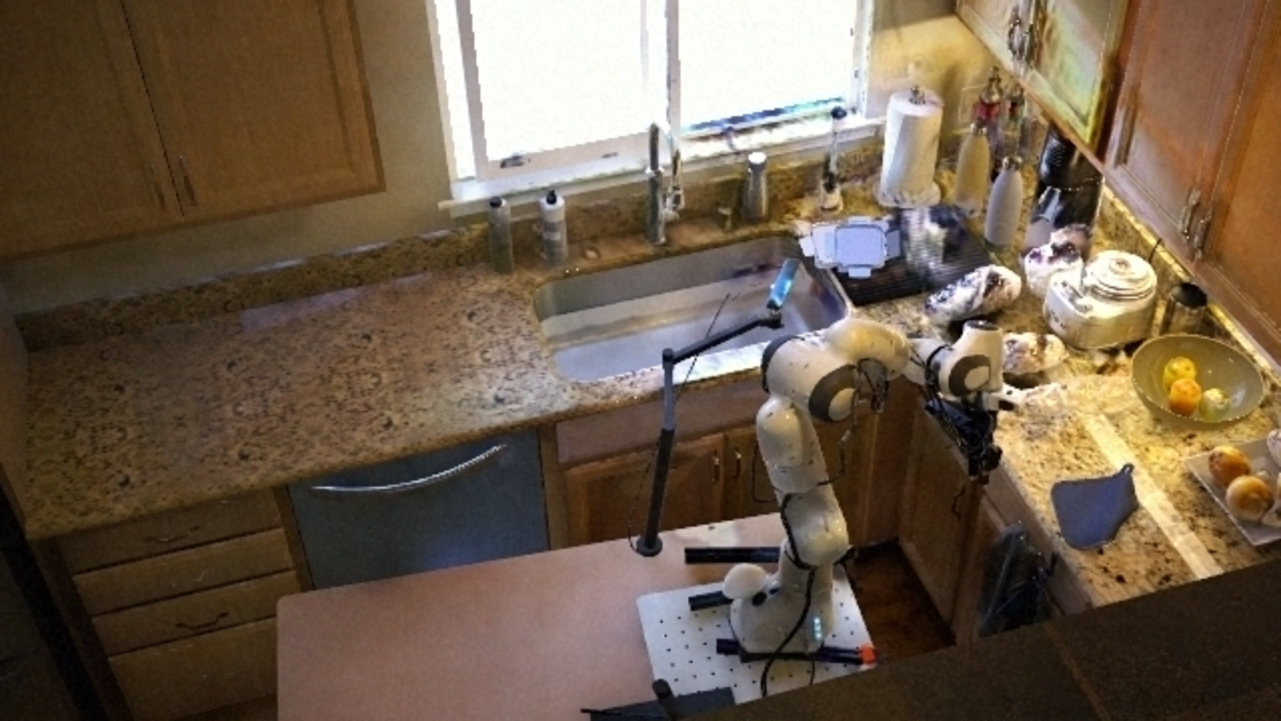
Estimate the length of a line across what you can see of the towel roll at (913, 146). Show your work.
Real span ≈ 13.8 cm
Endpoints: (884, 144), (936, 149)
Span in pixels = √((936 - 884)² + (149 - 144)²) = 52 px
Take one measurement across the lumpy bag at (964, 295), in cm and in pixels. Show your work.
Real span ≈ 25.3 cm
Endpoints: (922, 308), (1020, 280)
Span in pixels = √((1020 - 922)² + (308 - 280)²) = 102 px
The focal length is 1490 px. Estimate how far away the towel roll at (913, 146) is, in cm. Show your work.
Depth = focal length × real span / span in pixels = 1490 × 13.8 / 52 = 395.4 cm
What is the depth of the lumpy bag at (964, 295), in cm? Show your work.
Depth = focal length × real span / span in pixels = 1490 × 25.3 / 102 = 369.6 cm
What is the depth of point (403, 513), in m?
3.59
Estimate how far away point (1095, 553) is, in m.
3.14
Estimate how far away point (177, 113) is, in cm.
308.1
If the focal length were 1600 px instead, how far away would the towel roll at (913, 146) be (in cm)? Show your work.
Depth = focal length × real span / span in pixels = 1600 × 13.8 / 52 = 424.6 cm
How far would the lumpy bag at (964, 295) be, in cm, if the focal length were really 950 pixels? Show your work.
Depth = focal length × real span / span in pixels = 950 × 25.3 / 102 = 235.6 cm
